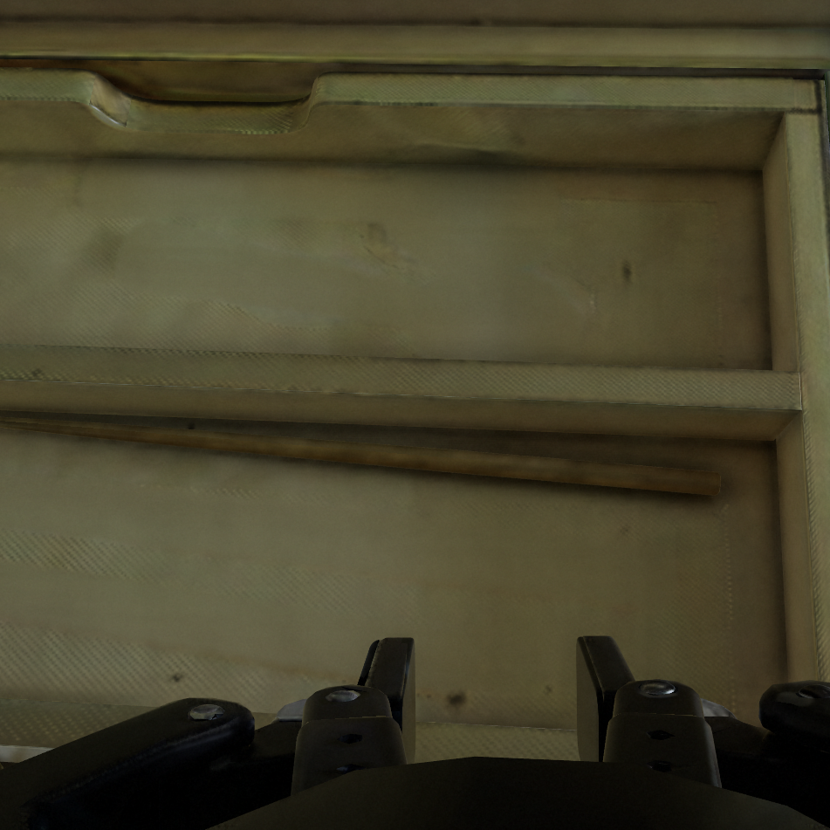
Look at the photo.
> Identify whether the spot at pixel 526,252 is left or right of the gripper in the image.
right
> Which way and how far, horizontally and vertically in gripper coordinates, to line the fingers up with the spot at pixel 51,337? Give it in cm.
left 14.2cm; up 7.1cm
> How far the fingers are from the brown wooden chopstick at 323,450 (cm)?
12.7cm
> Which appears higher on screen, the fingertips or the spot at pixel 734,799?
the fingertips
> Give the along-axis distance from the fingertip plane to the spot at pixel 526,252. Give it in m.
0.140m
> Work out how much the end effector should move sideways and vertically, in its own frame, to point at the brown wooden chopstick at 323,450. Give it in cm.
left 5.0cm; up 3.6cm
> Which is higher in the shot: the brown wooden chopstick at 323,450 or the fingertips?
the brown wooden chopstick at 323,450
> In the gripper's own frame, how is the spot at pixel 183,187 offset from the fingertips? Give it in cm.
left 10.5cm; up 12.3cm; forward 15.6cm
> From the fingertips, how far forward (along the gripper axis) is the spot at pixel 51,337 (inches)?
5.4in
